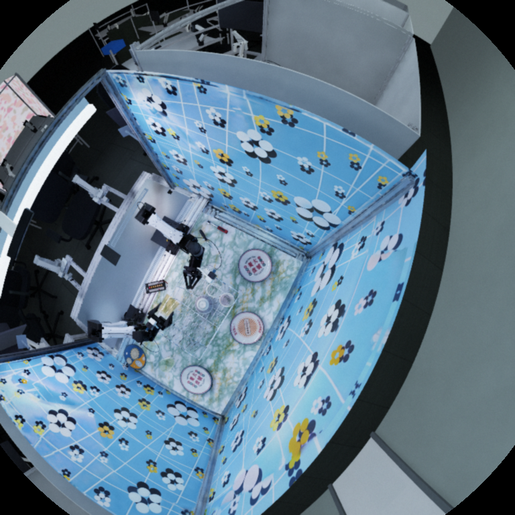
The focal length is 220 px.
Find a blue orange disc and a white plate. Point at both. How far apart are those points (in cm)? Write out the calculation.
Blue orange disc: at (130, 354), depth ≈ 116.5 cm
White plate: at (249, 261), depth ≈ 127.6 cm
Gap in the image plane ≈ 98.7 cm
Depth gap = 127.6 − 116.5 = 11.1 cm
Total distance = √(gap in the image plane² + depth gap²) = √(98.7² + 11.1²) = 99.3 cm
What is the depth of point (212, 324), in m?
1.20
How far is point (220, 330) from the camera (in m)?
1.22
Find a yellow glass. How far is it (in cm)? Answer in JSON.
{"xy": [169, 308], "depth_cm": 94.5}
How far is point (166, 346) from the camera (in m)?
1.19
